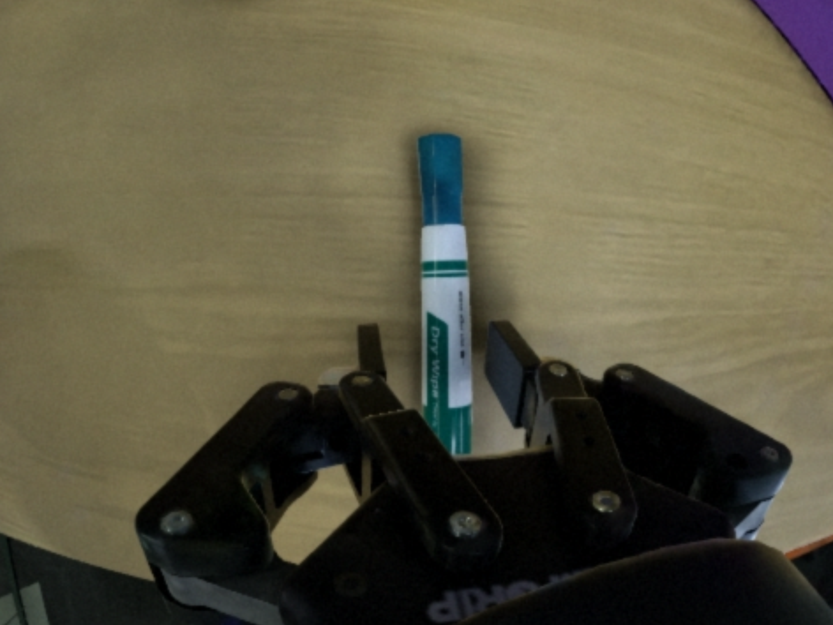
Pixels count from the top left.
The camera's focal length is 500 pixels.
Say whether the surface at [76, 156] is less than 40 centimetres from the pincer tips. yes
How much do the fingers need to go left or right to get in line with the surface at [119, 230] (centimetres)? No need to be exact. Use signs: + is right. -12
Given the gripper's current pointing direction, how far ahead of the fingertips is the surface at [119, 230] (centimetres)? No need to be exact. 3
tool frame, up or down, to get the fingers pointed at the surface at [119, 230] up
